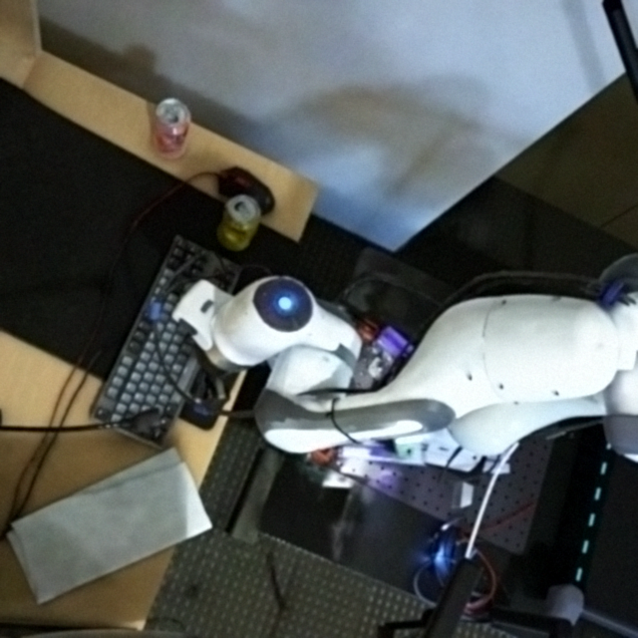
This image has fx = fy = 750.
Given the pink soda can at [169, 139] and the spot at pixel [530, 364], return the one farther from the camera. -> pink soda can at [169, 139]
What is the depth value of the white paper at [110, 512] in meters? -> 1.22
the depth at the spot at pixel [159, 602] in meters? -> 1.93
What's the depth to the yellow soda can at [245, 227] in meters? -> 1.31
The spot at pixel [429, 200] and the spot at pixel [282, 358]: which of them is farther from the lens? -> spot at pixel [429, 200]
please estimate depth for the spot at pixel [455, 215]
Measure in meters. -> 2.49
